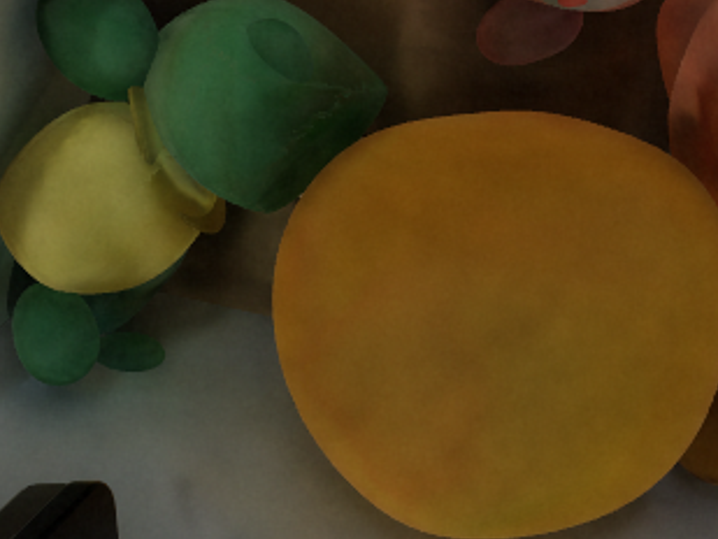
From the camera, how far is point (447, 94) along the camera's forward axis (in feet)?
0.539

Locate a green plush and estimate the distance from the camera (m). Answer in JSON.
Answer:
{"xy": [242, 89], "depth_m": 0.126}

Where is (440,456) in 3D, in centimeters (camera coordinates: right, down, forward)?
(1.0, 2.2, 11.6)

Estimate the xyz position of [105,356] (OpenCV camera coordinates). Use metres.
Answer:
(-0.037, 0.013, 0.162)

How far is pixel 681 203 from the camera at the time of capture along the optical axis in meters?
0.119

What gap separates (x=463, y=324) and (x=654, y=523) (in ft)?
0.231

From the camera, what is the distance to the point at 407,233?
118 mm

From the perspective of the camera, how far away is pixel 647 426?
4.57 inches

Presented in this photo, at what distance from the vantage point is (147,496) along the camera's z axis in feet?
0.465

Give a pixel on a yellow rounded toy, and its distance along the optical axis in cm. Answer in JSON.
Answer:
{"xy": [405, 286], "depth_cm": 11.6}

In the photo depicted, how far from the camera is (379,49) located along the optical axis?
161 mm

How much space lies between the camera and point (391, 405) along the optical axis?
11.7cm

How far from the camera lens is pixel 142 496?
0.465ft
